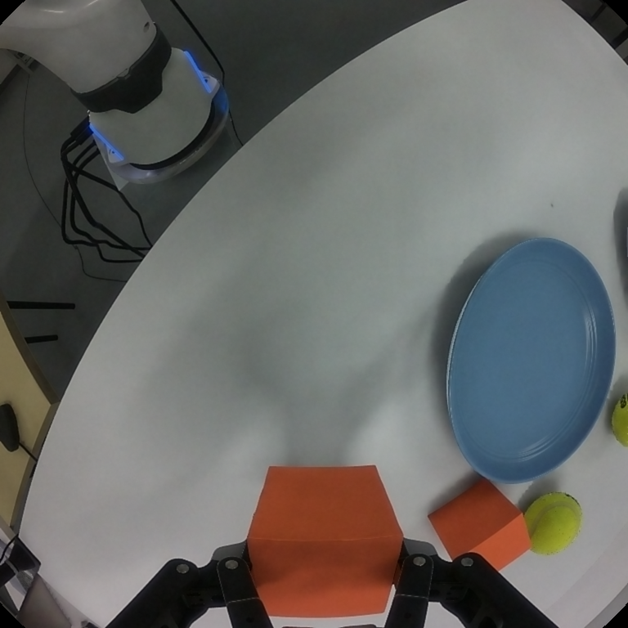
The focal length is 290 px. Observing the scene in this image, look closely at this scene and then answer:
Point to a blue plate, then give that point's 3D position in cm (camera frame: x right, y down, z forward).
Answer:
(513, 432), at (17.0, 10.1, 19.7)

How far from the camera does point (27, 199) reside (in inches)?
37.53

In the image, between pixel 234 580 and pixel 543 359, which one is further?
pixel 543 359

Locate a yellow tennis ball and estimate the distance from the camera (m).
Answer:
[558, 527], 0.146 m

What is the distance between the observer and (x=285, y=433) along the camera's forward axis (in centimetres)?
20.1

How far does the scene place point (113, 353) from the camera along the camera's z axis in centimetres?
20.0

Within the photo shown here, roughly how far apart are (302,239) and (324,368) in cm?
9.0

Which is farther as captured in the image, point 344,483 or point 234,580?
point 344,483

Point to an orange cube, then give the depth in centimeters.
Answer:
[335, 566], 8.5 centimeters

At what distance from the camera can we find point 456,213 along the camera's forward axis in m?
0.200

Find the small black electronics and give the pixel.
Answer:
(9, 417)

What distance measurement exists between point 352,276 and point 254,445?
0.142 meters

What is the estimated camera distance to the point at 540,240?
170 millimetres

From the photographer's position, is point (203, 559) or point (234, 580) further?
point (203, 559)

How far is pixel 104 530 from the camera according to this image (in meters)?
0.201

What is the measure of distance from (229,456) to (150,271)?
154 mm

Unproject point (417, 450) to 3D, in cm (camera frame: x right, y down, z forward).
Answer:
(8.0, 10.6, 20.1)

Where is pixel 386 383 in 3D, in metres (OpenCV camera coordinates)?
(0.051, 0.049, 0.201)

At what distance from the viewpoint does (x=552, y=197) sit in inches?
7.87

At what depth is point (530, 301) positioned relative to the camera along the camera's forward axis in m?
0.197

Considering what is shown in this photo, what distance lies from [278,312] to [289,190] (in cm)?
8.8
